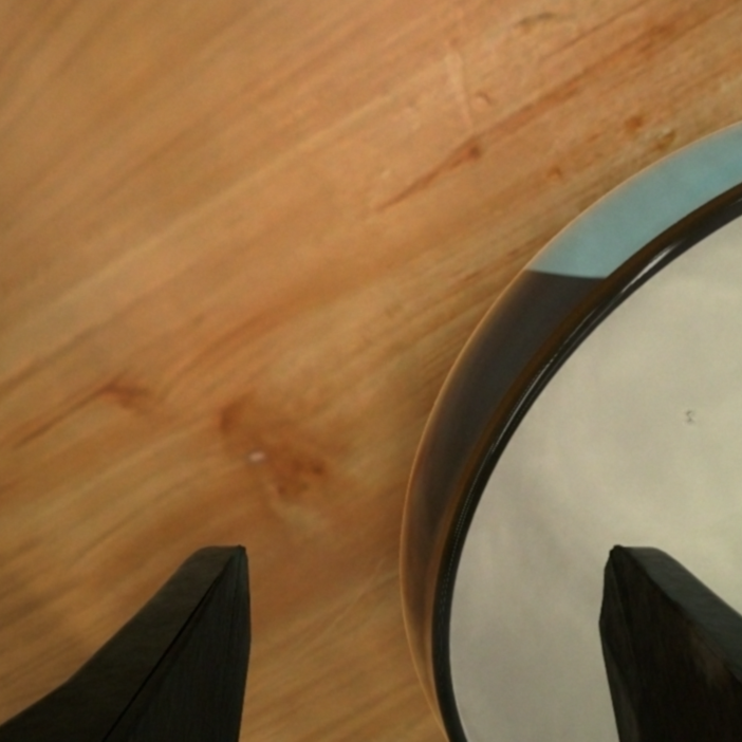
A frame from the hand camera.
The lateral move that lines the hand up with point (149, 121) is 1.7 inches to the left.
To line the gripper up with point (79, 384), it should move 2.4 inches to the left and 0.9 inches up.
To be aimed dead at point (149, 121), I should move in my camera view up.
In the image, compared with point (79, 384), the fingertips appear lower.
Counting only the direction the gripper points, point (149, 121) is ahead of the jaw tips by 1.9 inches.
